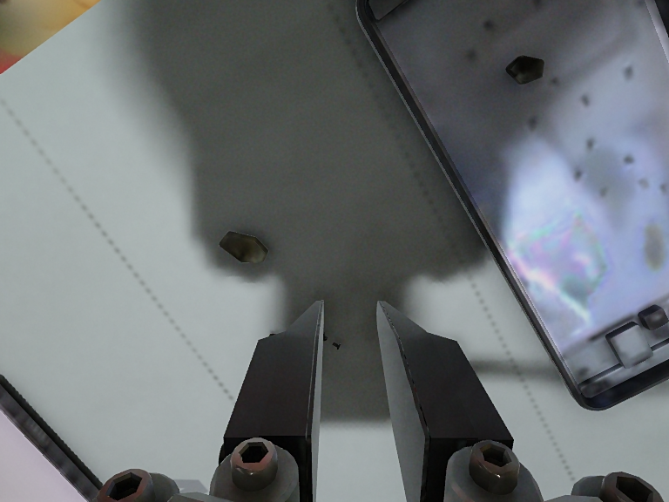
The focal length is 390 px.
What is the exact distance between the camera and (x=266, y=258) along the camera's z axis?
13.1cm

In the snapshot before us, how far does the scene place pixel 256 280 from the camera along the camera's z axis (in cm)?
13.3

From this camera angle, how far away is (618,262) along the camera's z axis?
12.8 centimetres

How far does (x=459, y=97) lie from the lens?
0.372 ft

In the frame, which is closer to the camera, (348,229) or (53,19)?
(348,229)

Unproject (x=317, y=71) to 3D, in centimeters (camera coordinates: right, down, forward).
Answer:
(-0.5, -5.2, 11.4)

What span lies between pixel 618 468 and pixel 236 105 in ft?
0.642

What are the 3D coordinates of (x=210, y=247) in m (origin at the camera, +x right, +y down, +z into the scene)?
(-0.041, -0.001, 0.129)

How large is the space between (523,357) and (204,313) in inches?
4.51

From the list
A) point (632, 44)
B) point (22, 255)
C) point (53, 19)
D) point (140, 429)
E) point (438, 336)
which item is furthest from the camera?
point (53, 19)

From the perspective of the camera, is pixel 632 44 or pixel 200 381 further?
pixel 200 381

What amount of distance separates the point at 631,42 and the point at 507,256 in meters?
0.068

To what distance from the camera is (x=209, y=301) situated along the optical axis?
135 millimetres

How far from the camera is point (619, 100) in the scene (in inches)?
4.47

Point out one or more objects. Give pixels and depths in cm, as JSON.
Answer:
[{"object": "dark scrap", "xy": [517, 69], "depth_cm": 10.8}, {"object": "dark flake", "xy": [239, 241], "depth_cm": 12.5}]

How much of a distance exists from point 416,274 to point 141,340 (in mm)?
99

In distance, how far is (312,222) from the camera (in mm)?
127

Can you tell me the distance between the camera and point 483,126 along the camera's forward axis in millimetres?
116
